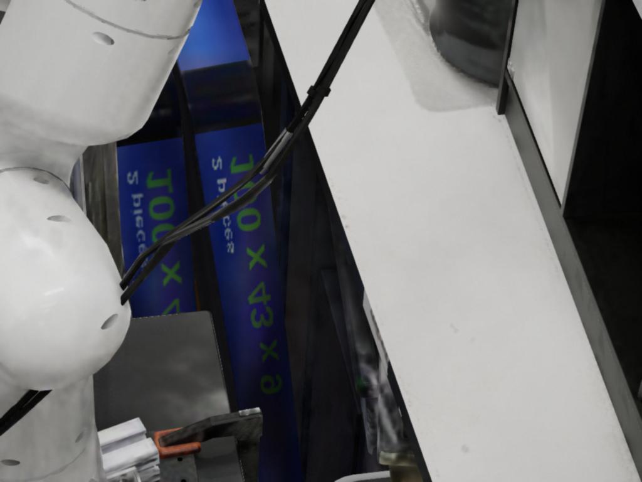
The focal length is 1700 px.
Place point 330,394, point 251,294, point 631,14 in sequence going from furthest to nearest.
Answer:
point 330,394 > point 251,294 > point 631,14

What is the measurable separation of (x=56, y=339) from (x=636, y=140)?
102.6 cm

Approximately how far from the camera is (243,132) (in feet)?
6.876

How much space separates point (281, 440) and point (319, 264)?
10.35 inches

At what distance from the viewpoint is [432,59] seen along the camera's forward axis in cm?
233.4

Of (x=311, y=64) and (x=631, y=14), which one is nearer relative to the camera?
(x=631, y=14)

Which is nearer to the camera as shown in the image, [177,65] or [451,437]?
[451,437]

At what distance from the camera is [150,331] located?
65.10 inches

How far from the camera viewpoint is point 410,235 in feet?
6.799

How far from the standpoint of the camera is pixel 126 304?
1.099 meters

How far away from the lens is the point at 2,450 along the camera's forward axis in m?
1.225

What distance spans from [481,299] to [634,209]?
0.686 ft

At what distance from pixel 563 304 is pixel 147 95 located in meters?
1.014

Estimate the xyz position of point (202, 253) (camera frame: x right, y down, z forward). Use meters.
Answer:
(-0.177, 0.018, 2.539)

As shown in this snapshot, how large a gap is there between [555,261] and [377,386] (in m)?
0.269

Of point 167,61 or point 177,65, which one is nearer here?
point 167,61

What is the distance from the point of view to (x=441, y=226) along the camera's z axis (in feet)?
6.845

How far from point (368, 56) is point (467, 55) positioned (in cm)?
13.8

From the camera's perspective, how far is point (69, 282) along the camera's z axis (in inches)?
41.83

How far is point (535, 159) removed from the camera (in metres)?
2.124

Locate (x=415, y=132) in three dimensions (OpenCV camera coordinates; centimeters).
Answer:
(12.3, -14.1, 221.7)

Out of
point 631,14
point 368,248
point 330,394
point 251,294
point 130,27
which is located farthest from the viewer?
point 330,394

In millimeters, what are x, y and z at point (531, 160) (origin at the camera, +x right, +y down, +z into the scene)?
(266, -101, 2139)
